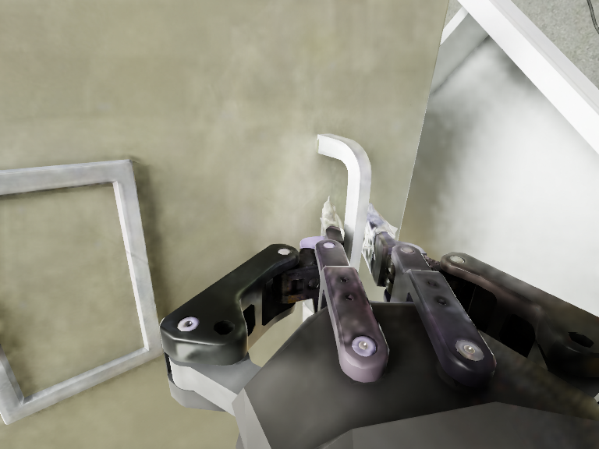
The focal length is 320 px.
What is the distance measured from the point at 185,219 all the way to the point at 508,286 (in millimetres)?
122

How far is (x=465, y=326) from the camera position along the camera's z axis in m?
0.083

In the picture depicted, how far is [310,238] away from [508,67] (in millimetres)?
403

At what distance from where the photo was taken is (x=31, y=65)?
0.277 feet

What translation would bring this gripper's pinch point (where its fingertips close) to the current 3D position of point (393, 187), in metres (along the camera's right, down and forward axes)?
(0.038, -0.029, 0.045)

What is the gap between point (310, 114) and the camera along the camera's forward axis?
15.0cm

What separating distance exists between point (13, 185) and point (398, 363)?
11.5 centimetres

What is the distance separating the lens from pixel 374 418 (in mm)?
65

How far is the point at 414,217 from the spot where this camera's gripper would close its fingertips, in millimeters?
398

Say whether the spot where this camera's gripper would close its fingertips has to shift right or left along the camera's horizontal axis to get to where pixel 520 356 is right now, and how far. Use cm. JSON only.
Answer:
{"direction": "right", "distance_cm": 3.1}

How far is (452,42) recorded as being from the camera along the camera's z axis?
0.374 metres

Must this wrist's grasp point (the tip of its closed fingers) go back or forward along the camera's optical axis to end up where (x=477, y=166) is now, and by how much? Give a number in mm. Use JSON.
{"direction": "forward", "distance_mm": 266}

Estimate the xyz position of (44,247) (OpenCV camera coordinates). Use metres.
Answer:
(-0.081, 0.007, 0.101)

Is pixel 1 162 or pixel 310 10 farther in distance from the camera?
pixel 310 10

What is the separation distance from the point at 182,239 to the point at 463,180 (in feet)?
1.451

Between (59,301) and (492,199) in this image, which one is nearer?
(59,301)

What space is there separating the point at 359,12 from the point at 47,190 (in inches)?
5.75

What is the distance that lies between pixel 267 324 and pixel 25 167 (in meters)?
0.090

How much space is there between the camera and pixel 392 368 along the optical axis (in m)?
0.077

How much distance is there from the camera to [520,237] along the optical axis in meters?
0.419

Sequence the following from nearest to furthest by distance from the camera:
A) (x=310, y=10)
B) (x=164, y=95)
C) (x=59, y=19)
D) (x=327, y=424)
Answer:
(x=327, y=424) < (x=59, y=19) < (x=164, y=95) < (x=310, y=10)

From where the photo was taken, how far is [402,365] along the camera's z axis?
7.8 cm

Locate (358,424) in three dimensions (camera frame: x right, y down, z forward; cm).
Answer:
(1.2, 4.1, 6.4)

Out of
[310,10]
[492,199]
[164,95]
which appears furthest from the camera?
[492,199]

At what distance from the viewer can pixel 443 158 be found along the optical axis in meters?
0.475

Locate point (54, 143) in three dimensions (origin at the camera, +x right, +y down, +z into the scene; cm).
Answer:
(-7.2, -2.4, 9.3)

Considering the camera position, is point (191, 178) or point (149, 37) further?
point (191, 178)
